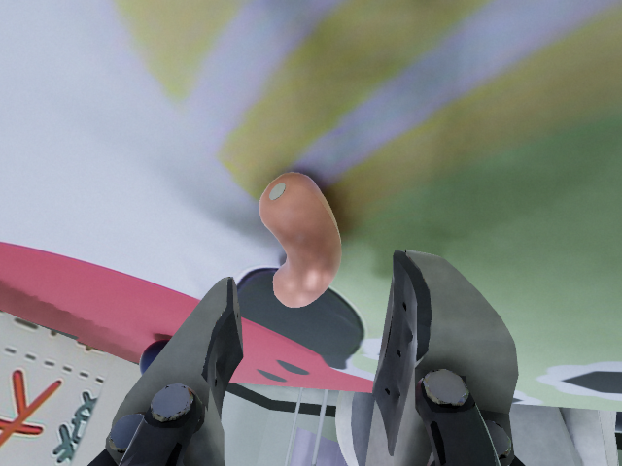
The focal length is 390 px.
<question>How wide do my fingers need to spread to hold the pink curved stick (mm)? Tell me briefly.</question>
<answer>I'd estimate 19 millimeters.</answer>
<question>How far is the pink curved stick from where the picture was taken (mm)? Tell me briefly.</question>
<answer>105 millimeters, roughly.</answer>
